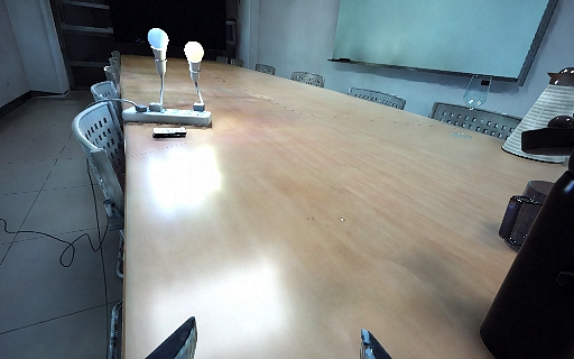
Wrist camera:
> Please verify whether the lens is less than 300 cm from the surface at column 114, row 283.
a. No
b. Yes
b
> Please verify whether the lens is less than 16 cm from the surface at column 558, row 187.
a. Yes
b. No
b
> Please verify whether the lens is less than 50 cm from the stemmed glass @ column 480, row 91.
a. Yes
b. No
b
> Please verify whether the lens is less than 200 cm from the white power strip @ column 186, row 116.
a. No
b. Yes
b
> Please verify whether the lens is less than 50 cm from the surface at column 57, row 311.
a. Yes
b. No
b
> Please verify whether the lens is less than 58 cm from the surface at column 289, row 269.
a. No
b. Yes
b
